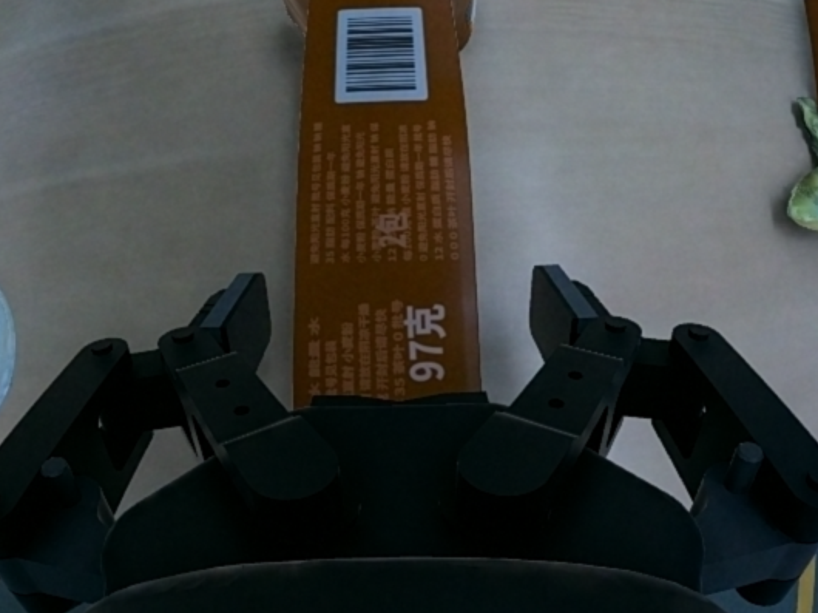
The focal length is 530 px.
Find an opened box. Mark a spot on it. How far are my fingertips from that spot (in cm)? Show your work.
Where the fingertips would meet: pixel (399, 295), depth ~ 15.6 cm
Opened box: pixel (363, 272), depth ~ 14.0 cm
Forward = object depth - fingertip depth = 14.0 - 15.6 = -1.6 cm
Right of the fingertips ~ -1.0 cm
Down from the fingertips ~ -0.7 cm
Straight-line distance = sqrt(forward**2 + right**2 + down**2) = sqrt((-1.6)**2 + (-1.0)**2 + (-0.7)**2) = 2.0 cm
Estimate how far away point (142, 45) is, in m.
0.226
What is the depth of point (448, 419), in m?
0.082
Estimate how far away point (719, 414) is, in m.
0.079
